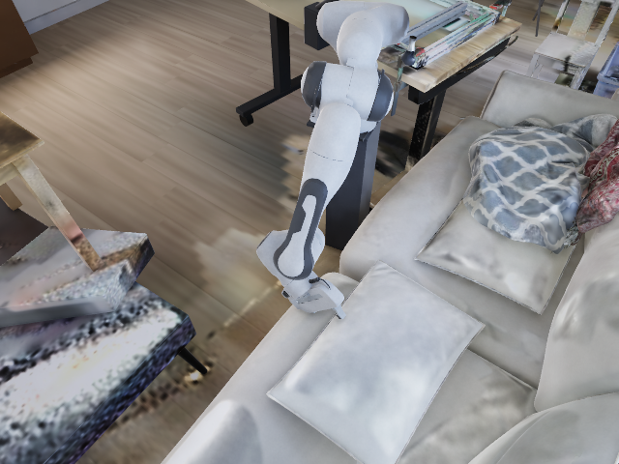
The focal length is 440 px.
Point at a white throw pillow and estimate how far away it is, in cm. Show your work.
Pixel: (394, 368)
Edges: (323, 330), (432, 400)
Apparent span = sqrt((432 - 323)^2 + (400 - 330)^2) = 130 px
Real span ≈ 31.7 cm
Distance from the camera = focal length * real span / apparent span = 440 * 31.7 / 130 = 107.3 cm
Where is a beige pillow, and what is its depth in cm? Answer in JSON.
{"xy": [523, 271], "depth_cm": 127.4}
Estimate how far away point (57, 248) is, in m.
1.307
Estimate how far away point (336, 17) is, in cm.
120.3
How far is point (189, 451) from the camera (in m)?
1.037
